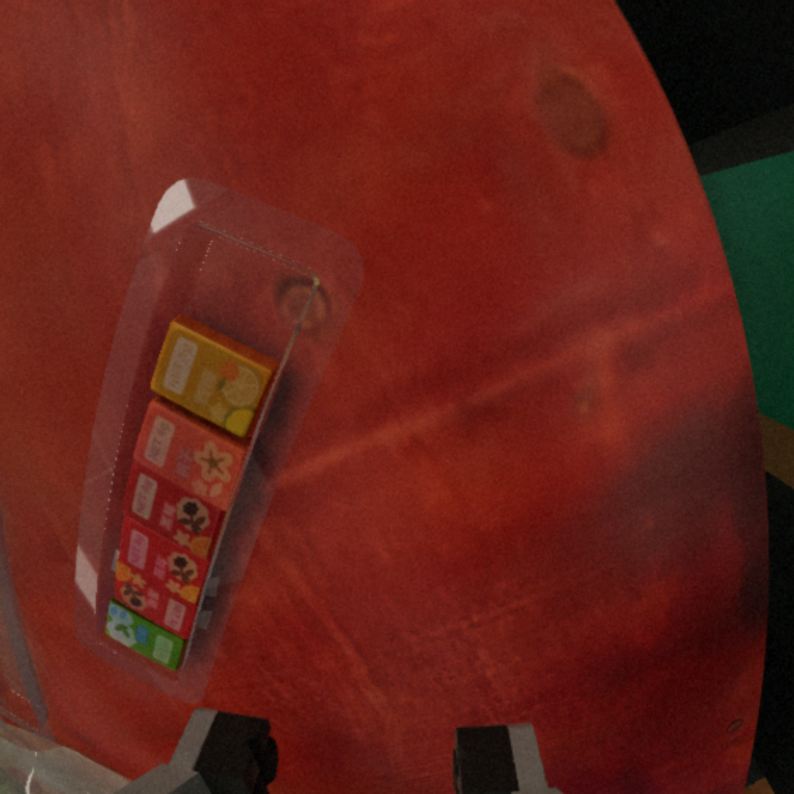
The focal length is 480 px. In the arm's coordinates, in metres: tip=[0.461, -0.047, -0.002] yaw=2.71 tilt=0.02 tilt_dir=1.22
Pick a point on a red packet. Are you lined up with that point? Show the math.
Red packet: pixel (156, 562)
Spot straight below the gripper: (375, 622)
Error right in the image ≈ -0.055 m
Error up in the image ≈ 0.021 m
Image right, in the arm's axes = (cos(yaw), sin(yaw)) = (cos(2.71), sin(2.71)) = (-0.908, 0.418)
Image up, in the arm's axes = (-sin(yaw), cos(yaw)) = (-0.418, -0.908)
Move = error right · image right + error up · image up = -0.055 · (-0.908, 0.418) + 0.021 · (-0.418, -0.908) = (0.041, -0.042) m
Target = tip + move = (0.461, -0.047) + (0.041, -0.042) = (0.502, -0.089) m
Distance to move = √(0.041² + (-0.042)²) = 0.059 m
Lined up (within 0.02 m)? 0.059 ≥ 0.02, so no
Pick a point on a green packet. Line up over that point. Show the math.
Green packet: pixel (120, 618)
Spot straight below the gripper: (375, 622)
Error right in the image ≈ -0.074 m
Error up in the image ≈ -0.001 m
Image right, in the arm's axes = (cos(yaw), sin(yaw)) = (cos(2.71), sin(2.71)) = (-0.908, 0.418)
Image up, in the arm's axes = (-sin(yaw), cos(yaw)) = (-0.418, -0.908)
Move = error right · image right + error up · image up = -0.074 · (-0.908, 0.418) + (-0.001) · (-0.418, -0.908) = (0.068, -0.030) m
Target = tip + move = (0.461, -0.047) + (0.068, -0.030) = (0.529, -0.077) m
Distance to move = √(0.068² + (-0.030)²) = 0.074 m
Lined up already (within 0.02 m)? 0.074 ≥ 0.02, so no
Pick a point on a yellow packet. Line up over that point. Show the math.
Yellow packet: pixel (227, 385)
Spot straight below the gripper: (375, 622)
Error right in the image ≈ -0.028 m
Error up in the image ≈ 0.065 m
Image right, in the arm's axes = (cos(yaw), sin(yaw)) = (cos(2.71), sin(2.71)) = (-0.908, 0.418)
Image up, in the arm's axes = (-sin(yaw), cos(yaw)) = (-0.418, -0.908)
Move = error right · image right + error up · image up = -0.028 · (-0.908, 0.418) + 0.065 · (-0.418, -0.908) = (-0.002, -0.071) m
Target = tip + move = (0.461, -0.047) + (-0.002, -0.071) = (0.459, -0.118) m
Distance to move = √((-0.002)² + (-0.071)²) = 0.071 m
Lined up already (within 0.02 m)? 0.071 ≥ 0.02, so no
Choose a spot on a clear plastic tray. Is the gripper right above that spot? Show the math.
Clear plastic tray: pixel (220, 276)
Spot straight below the gripper: (375, 622)
Error right in the image ≈ -0.031 m
Error up in the image ≈ 0.088 m
Image right, in the arm's axes = (cos(yaw), sin(yaw)) = (cos(2.71), sin(2.71)) = (-0.908, 0.418)
Image up, in the arm's axes = (-sin(yaw), cos(yaw)) = (-0.418, -0.908)
Move = error right · image right + error up · image up = -0.031 · (-0.908, 0.418) + 0.088 · (-0.418, -0.908) = (-0.009, -0.093) m
Target = tip + move = (0.461, -0.047) + (-0.009, -0.093) = (0.452, -0.140) m
Distance to move = √((-0.009)² + (-0.093)²) = 0.093 m
Lined up (within 0.02 m)? 0.093 ≥ 0.02, so no
